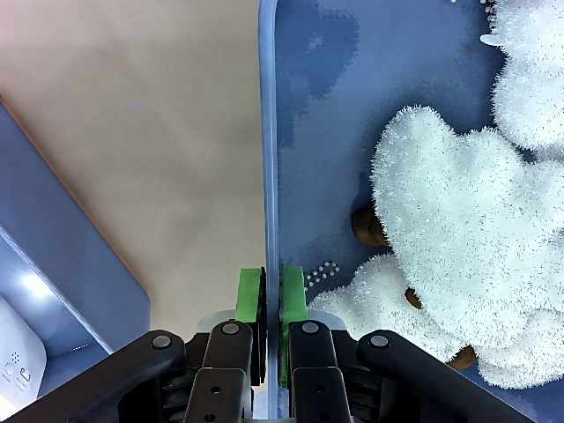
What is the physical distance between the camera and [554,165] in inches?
8.02

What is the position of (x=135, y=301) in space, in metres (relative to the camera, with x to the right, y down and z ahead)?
(-0.109, 0.067, 0.420)

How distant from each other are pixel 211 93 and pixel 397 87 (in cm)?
16.9

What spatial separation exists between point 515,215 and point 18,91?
0.30 meters

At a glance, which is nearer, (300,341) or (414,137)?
(300,341)

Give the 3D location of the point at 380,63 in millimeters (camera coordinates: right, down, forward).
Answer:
(37, -56, 214)

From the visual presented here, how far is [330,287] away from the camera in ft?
0.94

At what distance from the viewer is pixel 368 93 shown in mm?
221

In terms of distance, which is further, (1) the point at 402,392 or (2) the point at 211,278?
(2) the point at 211,278

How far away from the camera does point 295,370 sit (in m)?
0.14

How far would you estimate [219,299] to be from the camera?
470 mm

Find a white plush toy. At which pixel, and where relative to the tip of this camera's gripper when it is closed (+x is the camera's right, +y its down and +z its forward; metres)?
[437, 201], offset (0.061, -0.032, 0.005)

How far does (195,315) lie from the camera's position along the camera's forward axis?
18.84 inches

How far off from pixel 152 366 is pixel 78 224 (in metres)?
0.26

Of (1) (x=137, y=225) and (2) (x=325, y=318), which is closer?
(2) (x=325, y=318)

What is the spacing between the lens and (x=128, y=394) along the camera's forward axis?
0.15m

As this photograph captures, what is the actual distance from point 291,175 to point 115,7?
16.4cm

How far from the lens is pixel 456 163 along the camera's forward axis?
20.7 centimetres
